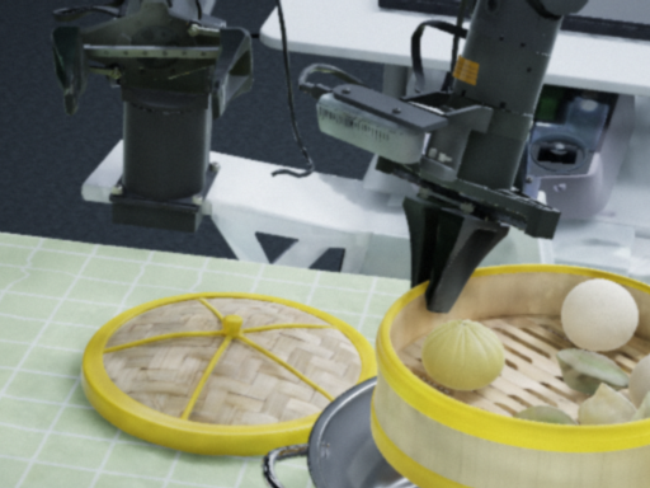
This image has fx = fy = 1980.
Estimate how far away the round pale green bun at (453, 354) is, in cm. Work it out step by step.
True size ≈ 5.2 cm
Edge pixels: (421, 354), (504, 354)
Size in the image = 504 - 421 = 83 px
Depth = focal length · true size / size in the image = 1980 · 5.2 / 83 = 124.0 cm
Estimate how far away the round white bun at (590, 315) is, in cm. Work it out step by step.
True size ≈ 5.0 cm
Edge pixels: (561, 315), (638, 315)
Size in the image = 638 - 561 = 77 px
Depth = focal length · true size / size in the image = 1980 · 5.0 / 77 = 128.6 cm
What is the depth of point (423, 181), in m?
1.289
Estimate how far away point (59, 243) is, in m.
1.674
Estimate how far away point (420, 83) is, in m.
1.328
